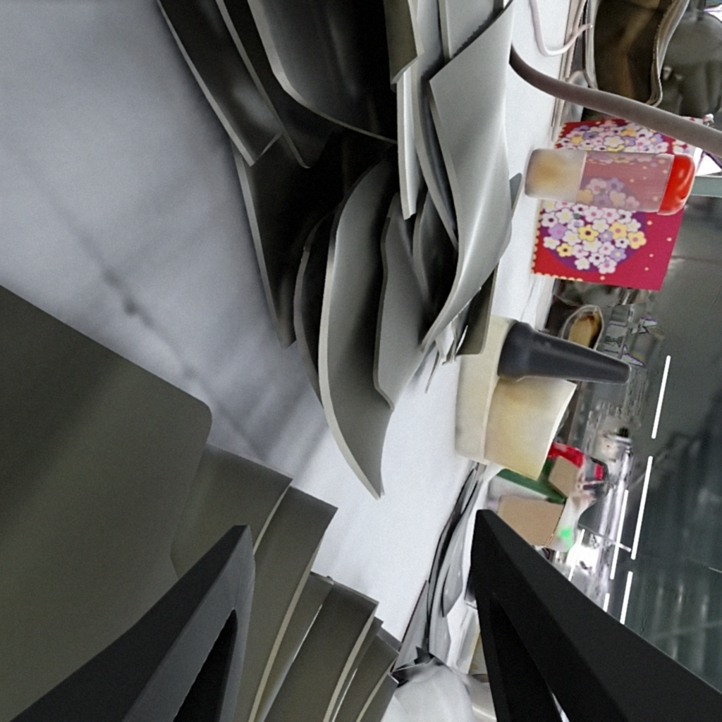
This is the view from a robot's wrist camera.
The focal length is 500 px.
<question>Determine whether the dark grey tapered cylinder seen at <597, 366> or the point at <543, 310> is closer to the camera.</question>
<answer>the dark grey tapered cylinder seen at <597, 366></answer>
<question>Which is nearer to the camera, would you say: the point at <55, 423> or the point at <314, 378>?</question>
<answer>the point at <55, 423></answer>
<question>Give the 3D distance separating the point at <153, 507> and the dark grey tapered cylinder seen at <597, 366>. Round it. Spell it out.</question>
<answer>fifty centimetres</answer>
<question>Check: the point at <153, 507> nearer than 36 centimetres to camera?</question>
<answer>yes</answer>
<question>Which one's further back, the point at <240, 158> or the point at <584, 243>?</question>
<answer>the point at <584, 243></answer>
